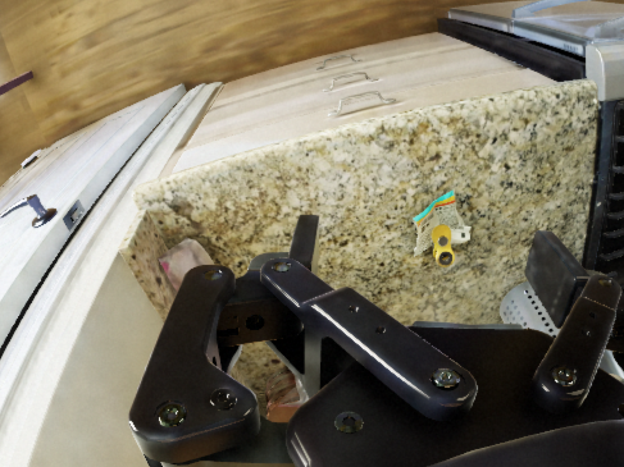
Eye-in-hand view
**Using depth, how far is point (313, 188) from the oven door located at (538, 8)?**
Estimated: 69.6 centimetres.

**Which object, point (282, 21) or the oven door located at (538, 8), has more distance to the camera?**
I'd go with point (282, 21).

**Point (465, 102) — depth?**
Roughly 55.4 centimetres.

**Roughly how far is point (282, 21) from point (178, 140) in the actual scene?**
Best guess: 65.7 centimetres.

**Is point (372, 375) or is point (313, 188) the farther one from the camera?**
Point (313, 188) is further away.

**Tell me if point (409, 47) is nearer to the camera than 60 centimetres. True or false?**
false

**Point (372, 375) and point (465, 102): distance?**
It comes to 56.0 centimetres.

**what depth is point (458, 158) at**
Depth: 59.4 centimetres.

